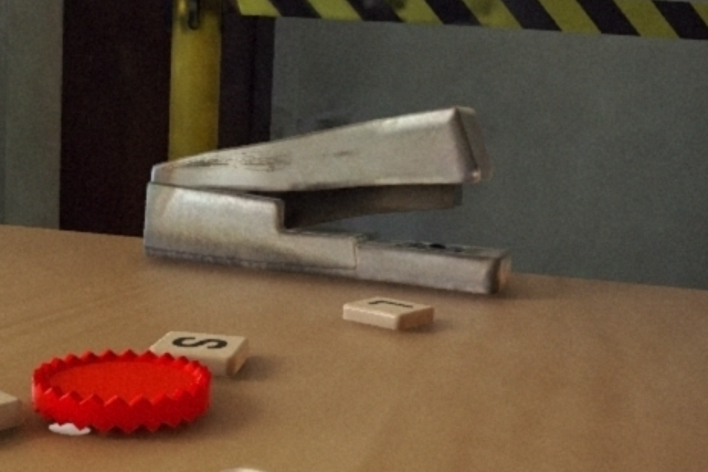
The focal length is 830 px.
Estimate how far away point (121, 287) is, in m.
0.265
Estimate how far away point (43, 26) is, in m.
1.071
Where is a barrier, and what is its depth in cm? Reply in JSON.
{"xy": [667, 17], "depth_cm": 107.6}
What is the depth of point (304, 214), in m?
0.306
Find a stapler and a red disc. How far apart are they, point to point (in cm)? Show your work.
Stapler: at (191, 219), depth ≈ 31.7 cm
Red disc: at (142, 382), depth ≈ 14.9 cm
Gap in the image plane ≈ 3.1 cm
Depth gap = 31.7 - 14.9 = 16.8 cm
Total distance = √(gap in the image plane² + depth gap²) = √(3.1² + 16.8²) = 17.1 cm
